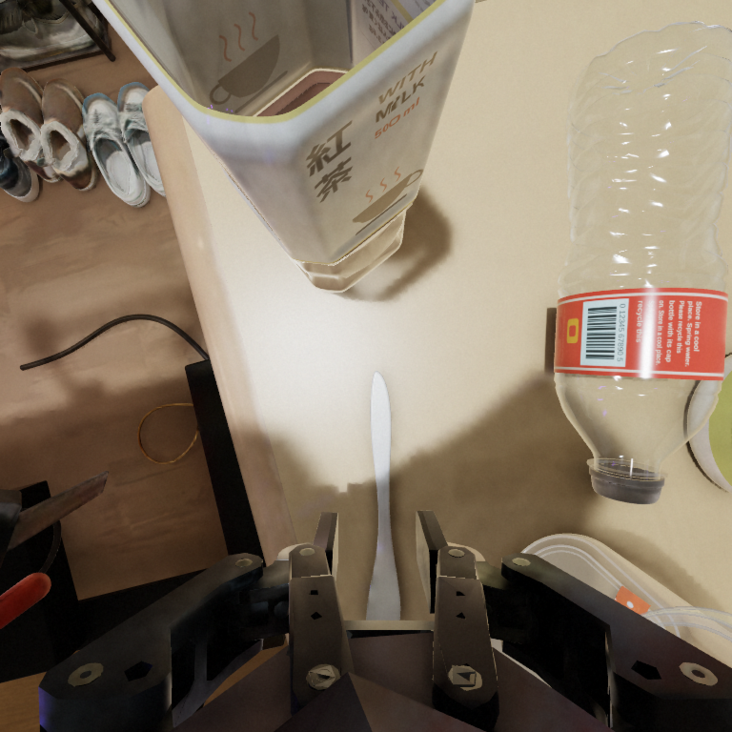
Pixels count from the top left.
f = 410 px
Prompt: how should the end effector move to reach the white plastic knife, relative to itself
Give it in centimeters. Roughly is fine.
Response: right 1 centimetre, down 4 centimetres and forward 5 centimetres

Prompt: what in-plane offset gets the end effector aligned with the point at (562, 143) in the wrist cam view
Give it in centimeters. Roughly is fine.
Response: right 10 centimetres and up 19 centimetres

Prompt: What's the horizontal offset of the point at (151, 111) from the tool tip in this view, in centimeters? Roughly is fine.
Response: left 13 centimetres

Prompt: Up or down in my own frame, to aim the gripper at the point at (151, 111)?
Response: up

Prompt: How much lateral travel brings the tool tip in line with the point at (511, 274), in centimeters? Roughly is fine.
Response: right 8 centimetres

